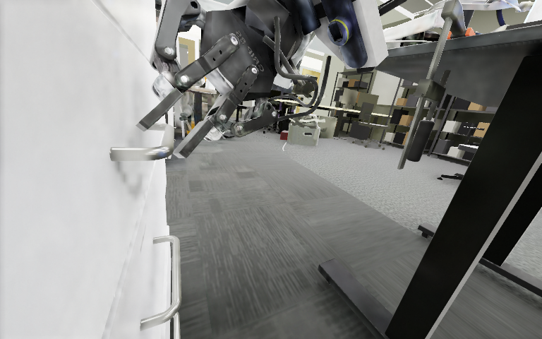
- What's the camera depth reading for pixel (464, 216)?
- 369mm
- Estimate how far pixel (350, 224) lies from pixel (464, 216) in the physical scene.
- 825mm
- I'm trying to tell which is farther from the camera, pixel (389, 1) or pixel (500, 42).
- pixel (500, 42)
